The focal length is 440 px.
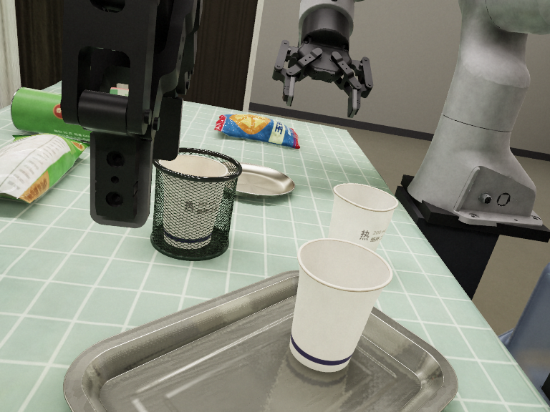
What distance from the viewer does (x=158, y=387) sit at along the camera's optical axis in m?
0.31

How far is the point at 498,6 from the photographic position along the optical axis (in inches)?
23.44

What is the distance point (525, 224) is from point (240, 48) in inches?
50.82

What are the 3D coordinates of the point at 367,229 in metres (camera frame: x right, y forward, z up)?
(0.098, 0.465, -0.026)

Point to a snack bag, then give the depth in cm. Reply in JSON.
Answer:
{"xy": [269, 132], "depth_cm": 89.7}

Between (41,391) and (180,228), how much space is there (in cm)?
20.4

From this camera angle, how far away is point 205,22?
1566 millimetres

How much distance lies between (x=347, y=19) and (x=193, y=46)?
0.52 metres

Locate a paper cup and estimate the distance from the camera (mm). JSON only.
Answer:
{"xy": [346, 267], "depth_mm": 373}

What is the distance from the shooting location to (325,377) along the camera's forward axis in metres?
0.34

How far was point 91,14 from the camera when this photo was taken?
13.2cm

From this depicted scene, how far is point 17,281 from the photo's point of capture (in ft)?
1.28

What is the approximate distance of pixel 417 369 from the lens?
363 mm

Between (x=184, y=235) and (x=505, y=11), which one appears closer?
(x=184, y=235)

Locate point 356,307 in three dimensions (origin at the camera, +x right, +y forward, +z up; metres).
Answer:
(0.060, 0.318, -0.074)

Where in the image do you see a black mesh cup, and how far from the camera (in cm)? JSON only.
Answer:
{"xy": [212, 250], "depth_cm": 48.4}

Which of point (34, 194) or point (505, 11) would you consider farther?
point (505, 11)

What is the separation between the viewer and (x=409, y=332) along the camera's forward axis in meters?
0.38

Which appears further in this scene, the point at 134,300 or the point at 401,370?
the point at 134,300

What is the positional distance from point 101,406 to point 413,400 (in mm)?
222
